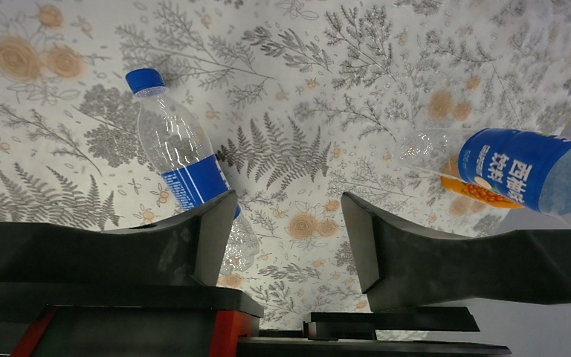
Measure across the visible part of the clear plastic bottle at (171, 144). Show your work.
True size ≈ 6.0 cm
Opposite edges: (147, 157), (203, 128)
Size in the image = √((203 - 147)² + (157 - 128)²) = 63 px
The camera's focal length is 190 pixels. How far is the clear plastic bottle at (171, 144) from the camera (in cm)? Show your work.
Depth = focal length · true size / size in the image = 190 · 6.0 / 63 = 18.1 cm
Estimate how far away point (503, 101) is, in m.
0.288
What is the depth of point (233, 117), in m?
0.236
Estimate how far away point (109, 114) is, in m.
0.216
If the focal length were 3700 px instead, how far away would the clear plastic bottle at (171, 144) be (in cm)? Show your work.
Depth = focal length · true size / size in the image = 3700 · 6.0 / 63 = 352.4 cm
